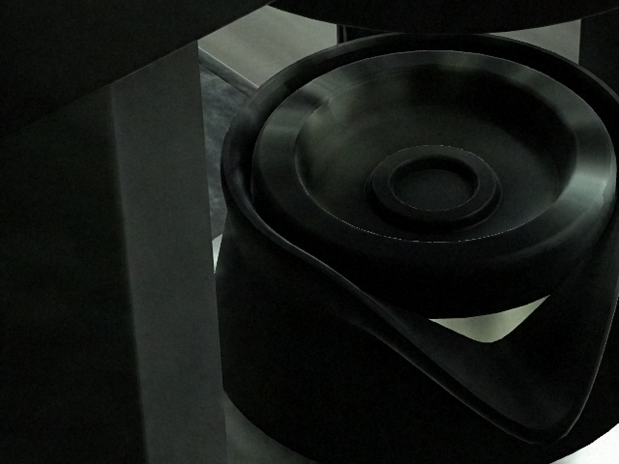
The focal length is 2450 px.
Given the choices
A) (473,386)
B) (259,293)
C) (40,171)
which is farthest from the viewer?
(259,293)

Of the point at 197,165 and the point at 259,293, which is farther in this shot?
the point at 259,293

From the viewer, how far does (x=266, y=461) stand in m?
0.505

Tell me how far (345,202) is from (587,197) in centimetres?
5.1

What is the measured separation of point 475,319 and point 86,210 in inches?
14.22

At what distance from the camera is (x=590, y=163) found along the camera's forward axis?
0.500 metres

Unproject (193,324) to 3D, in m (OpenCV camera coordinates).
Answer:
(-0.016, 0.013, 0.335)

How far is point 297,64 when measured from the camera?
52.9 cm

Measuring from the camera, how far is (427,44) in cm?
53.6

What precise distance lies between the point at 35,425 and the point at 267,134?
0.229 meters

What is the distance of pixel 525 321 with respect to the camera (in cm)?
48.8

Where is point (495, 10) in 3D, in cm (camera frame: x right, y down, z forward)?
(3.1, -3.7, 40.6)

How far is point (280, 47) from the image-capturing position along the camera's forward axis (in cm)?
236.8

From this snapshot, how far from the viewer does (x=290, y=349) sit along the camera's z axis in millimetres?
494

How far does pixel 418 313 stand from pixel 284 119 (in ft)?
0.186

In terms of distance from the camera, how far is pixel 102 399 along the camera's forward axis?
0.960 feet

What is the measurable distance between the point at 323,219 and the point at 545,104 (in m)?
0.060

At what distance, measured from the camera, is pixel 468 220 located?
0.501m

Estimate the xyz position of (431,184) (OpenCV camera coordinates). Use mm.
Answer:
(26, -10, 514)

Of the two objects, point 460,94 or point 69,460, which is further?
point 460,94

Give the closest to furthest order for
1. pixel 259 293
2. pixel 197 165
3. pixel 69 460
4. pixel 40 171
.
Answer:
pixel 40 171
pixel 69 460
pixel 197 165
pixel 259 293

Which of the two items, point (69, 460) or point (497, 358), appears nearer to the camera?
point (69, 460)

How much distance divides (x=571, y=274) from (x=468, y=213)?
26mm
